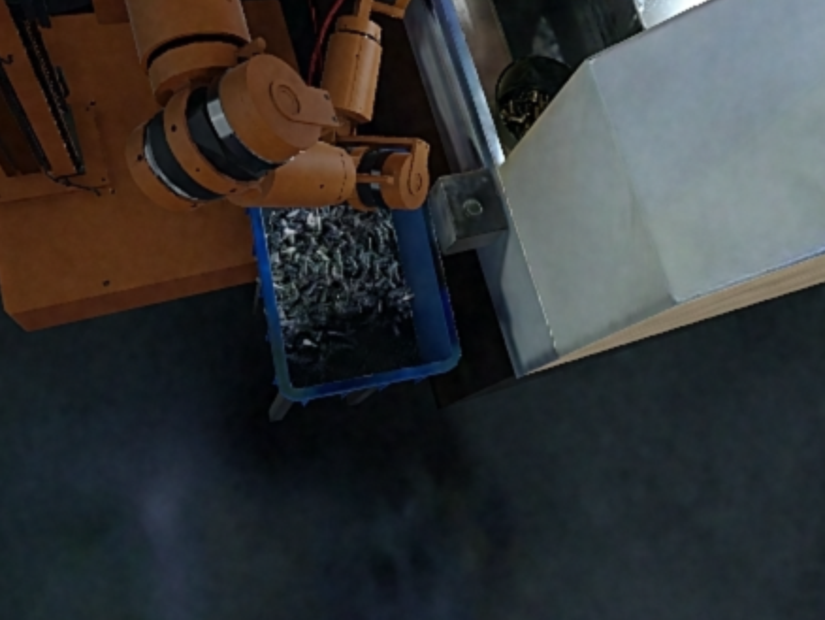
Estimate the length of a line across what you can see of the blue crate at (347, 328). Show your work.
Physical size ≈ 26.8 cm
Opposite edges: (263, 308), (444, 276)
Apparent size = √((444 - 263)² + (308 - 276)²) = 184 px
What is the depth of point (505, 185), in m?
1.271
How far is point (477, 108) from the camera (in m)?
1.303
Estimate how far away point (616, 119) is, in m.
0.958
